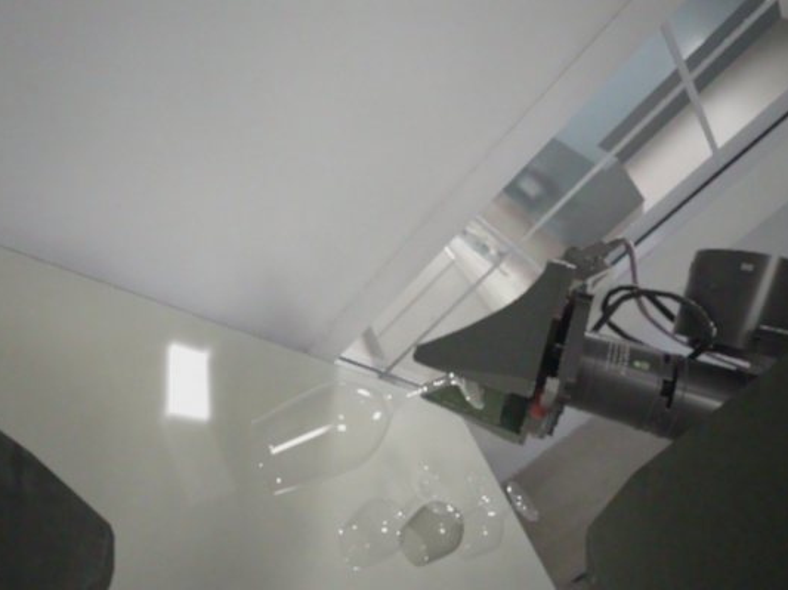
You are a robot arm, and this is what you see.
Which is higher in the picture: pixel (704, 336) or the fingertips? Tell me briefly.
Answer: In the picture, pixel (704, 336) appears higher than the fingertips.
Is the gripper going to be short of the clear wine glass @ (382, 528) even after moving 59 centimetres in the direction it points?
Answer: no
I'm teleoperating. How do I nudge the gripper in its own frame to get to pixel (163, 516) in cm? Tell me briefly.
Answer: Looks like 17 centimetres left, 14 centimetres down and 30 centimetres forward.
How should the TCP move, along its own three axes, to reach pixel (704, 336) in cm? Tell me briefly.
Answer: Should be 21 centimetres right, 2 centimetres up and 19 centimetres forward.
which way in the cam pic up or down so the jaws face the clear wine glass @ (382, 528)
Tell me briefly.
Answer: It's down.
